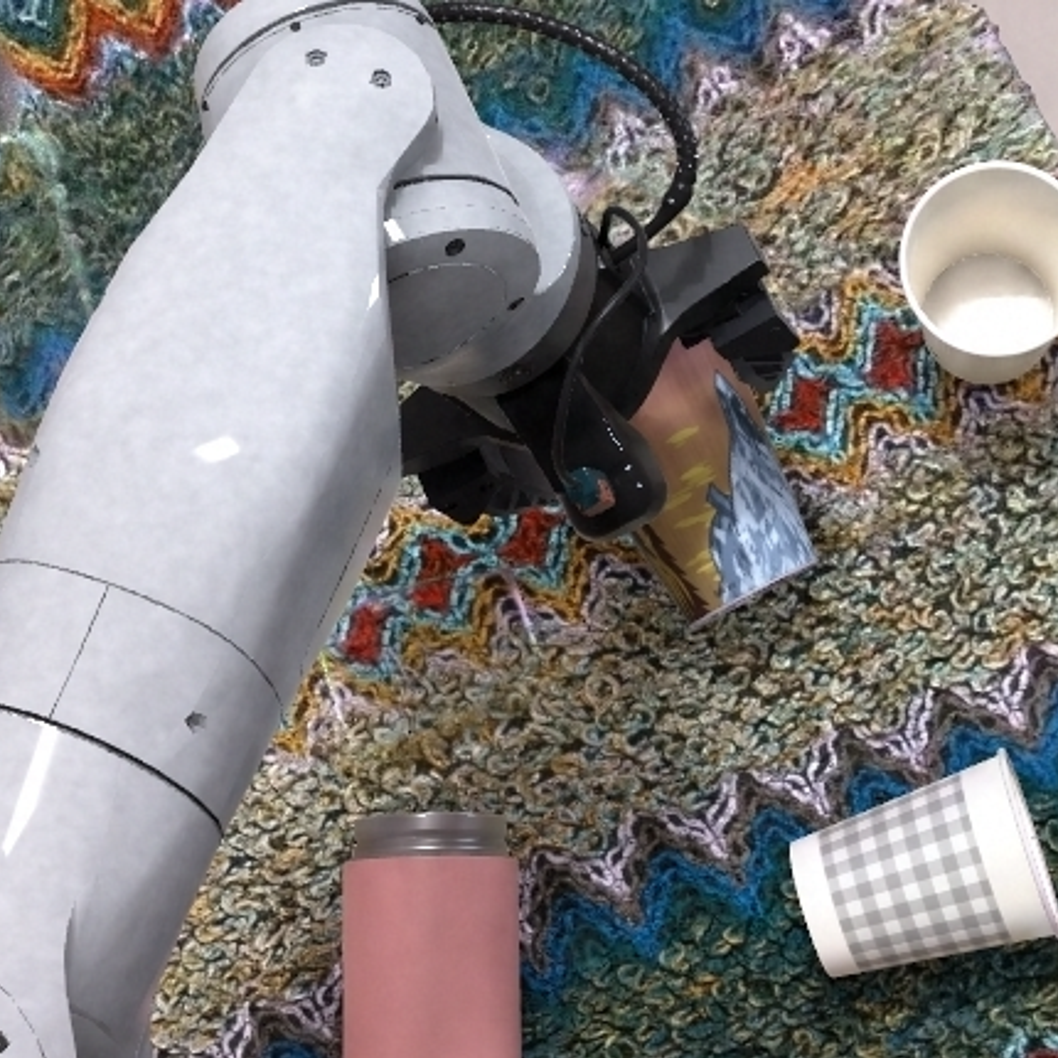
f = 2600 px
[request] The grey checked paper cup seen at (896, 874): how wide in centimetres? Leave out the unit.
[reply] 6.0
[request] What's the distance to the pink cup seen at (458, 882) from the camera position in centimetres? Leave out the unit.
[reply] 96.1
